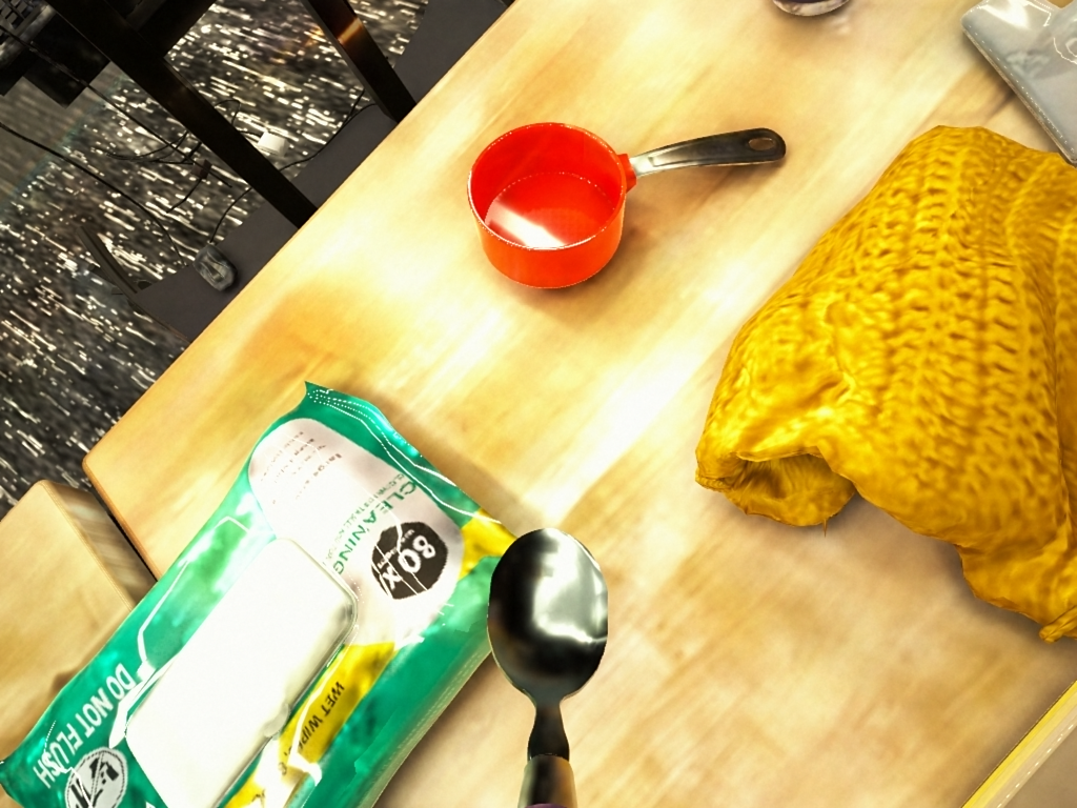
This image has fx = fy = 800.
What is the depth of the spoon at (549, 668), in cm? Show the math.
Actual size ≈ 2.5 cm
Edges: (498, 668), (598, 668)
Size in the image = 598 − 498 = 100 px
Depth = focal length × actual size ÷ size in the image = 800 × 2.5 ÷ 100 = 20.0 cm
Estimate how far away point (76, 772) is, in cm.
34.7
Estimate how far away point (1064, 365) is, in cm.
27.9
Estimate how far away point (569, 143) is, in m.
0.390
